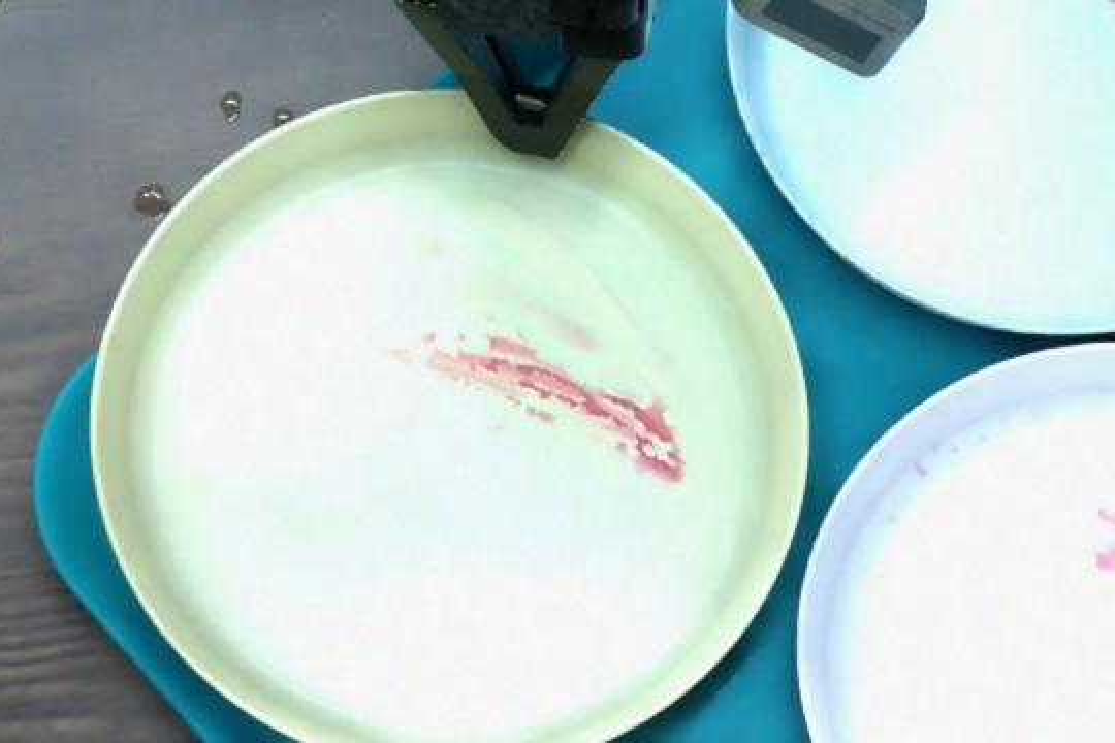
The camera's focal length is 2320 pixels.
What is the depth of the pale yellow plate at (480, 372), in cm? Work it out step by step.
Physical span ~ 18.6 cm
Edge pixels: (90, 415), (808, 415)
Span in the image = 808 - 90 = 718 px
Depth = focal length * physical span / span in the image = 2320 * 18.6 / 718 = 60.1 cm
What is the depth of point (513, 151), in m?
0.64
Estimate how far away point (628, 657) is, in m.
0.60
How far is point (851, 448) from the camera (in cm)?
66.2
